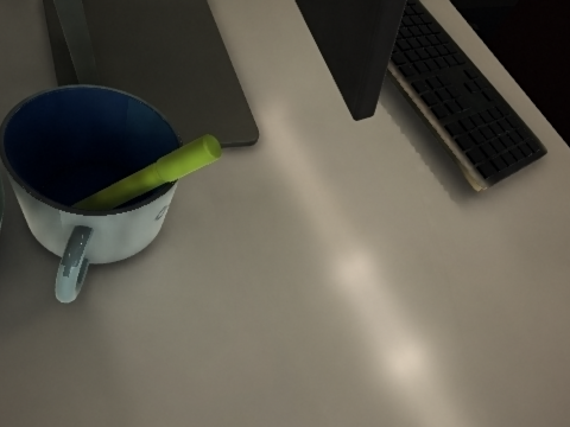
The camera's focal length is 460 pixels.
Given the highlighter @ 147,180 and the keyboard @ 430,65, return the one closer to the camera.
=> highlighter
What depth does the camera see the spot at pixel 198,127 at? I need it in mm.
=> 430
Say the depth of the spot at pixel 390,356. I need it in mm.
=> 372
